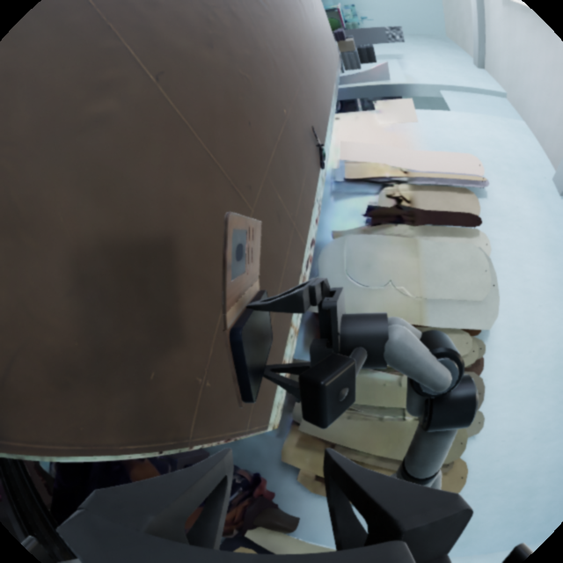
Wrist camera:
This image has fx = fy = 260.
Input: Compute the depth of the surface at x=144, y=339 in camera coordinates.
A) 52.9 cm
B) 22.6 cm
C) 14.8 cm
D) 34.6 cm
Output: D
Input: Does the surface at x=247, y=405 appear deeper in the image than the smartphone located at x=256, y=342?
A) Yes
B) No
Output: A
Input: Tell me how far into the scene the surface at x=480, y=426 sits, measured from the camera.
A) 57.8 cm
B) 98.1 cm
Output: B
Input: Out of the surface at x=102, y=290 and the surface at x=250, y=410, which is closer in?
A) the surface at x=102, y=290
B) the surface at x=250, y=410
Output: A
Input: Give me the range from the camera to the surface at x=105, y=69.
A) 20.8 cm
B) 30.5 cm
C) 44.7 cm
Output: A
